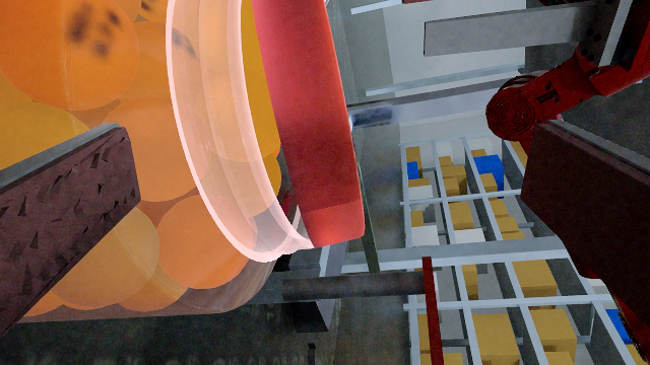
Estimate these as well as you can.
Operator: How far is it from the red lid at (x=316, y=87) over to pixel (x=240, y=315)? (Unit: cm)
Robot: 49.0 cm
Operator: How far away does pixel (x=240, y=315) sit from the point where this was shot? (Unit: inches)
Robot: 21.4 in
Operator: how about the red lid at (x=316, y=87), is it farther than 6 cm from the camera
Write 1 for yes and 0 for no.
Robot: 1
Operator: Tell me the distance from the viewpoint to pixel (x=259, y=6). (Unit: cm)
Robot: 11.7 cm
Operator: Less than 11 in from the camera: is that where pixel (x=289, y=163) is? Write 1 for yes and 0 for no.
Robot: 1
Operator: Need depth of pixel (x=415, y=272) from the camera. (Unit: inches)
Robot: 13.6 in
